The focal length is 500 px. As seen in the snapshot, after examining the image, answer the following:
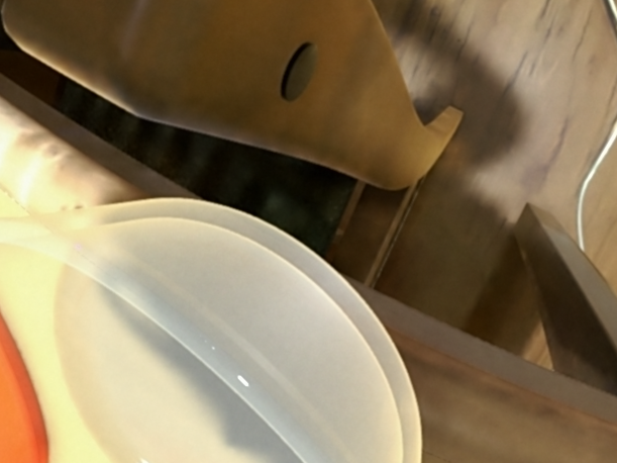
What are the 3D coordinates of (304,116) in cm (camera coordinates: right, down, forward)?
(-0.1, -2.0, 8.6)

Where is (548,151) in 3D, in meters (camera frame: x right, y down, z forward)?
(0.428, -0.141, 0.804)

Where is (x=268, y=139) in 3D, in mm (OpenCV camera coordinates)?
(-6, -14, 77)

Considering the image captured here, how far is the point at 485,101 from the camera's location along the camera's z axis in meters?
0.82

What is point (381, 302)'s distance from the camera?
0.734 ft

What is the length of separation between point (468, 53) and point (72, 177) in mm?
794

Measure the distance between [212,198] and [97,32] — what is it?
1.500ft

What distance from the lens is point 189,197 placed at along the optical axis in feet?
0.82

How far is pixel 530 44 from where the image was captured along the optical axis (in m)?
0.77

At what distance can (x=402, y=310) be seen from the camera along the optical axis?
22.3 cm

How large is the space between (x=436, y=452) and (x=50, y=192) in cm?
16.8

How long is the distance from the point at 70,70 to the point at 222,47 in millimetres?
17

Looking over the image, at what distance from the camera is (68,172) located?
182mm

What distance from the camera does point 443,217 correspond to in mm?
896

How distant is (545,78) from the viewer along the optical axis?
77.6cm

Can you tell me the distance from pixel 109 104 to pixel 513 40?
675 millimetres

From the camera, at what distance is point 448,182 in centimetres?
87.8
